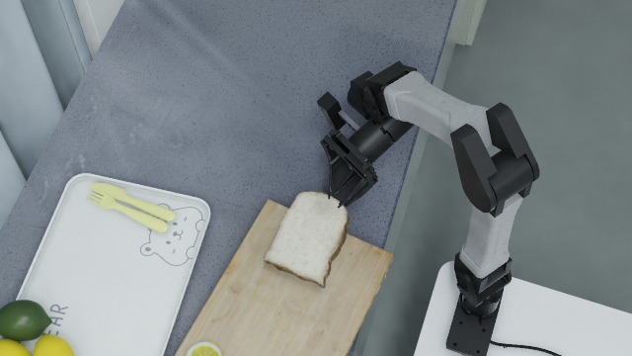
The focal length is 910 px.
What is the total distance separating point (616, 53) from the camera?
2793 millimetres

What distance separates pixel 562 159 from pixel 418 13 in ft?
3.312

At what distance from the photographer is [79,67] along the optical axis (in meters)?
1.693

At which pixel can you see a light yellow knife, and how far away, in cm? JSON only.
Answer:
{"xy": [117, 193], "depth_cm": 156.6}

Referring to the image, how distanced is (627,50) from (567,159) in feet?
1.493

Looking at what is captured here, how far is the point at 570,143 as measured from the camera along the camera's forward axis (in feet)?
8.640

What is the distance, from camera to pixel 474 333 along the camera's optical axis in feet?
5.077

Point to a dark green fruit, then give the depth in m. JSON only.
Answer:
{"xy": [24, 319], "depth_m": 1.395}

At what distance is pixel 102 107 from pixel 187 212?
0.276 metres

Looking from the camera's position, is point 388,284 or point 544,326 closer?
point 544,326

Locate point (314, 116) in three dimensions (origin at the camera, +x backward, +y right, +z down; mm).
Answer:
(-1658, -3, -112)

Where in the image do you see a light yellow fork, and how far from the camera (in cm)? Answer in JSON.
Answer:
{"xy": [137, 216], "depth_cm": 154.1}

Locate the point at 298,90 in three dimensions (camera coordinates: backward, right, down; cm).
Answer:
(-168.5, -3.2, -16.2)

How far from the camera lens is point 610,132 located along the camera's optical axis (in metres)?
2.654

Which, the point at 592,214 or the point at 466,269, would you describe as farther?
the point at 592,214

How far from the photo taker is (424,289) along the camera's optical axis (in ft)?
7.906

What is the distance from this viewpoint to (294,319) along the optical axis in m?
1.447

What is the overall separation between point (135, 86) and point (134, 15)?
16.9 cm

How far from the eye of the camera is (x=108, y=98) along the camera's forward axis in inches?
65.90

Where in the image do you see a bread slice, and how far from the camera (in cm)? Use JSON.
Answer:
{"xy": [321, 220], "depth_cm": 144.6}

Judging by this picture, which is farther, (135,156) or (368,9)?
(368,9)
